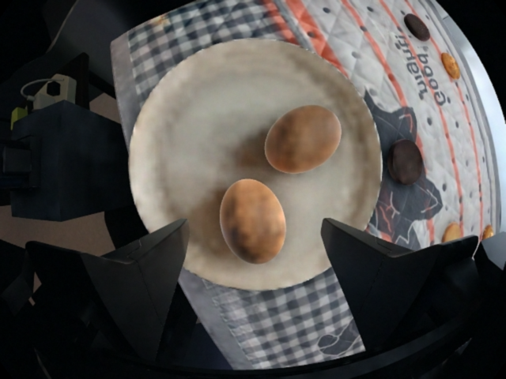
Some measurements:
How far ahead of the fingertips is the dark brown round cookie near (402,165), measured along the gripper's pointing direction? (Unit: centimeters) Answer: 5.5 cm
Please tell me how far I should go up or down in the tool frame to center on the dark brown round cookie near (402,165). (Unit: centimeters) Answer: up by 2.4 cm
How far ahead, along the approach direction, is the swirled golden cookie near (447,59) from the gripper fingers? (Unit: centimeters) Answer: 9.9 cm
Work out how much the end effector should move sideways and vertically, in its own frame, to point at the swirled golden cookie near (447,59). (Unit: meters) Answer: right by 0.271 m and up by 0.173 m
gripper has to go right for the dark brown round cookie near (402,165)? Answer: yes
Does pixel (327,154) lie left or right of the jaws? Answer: right
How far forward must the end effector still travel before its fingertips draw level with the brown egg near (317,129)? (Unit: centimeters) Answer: 2.5 cm
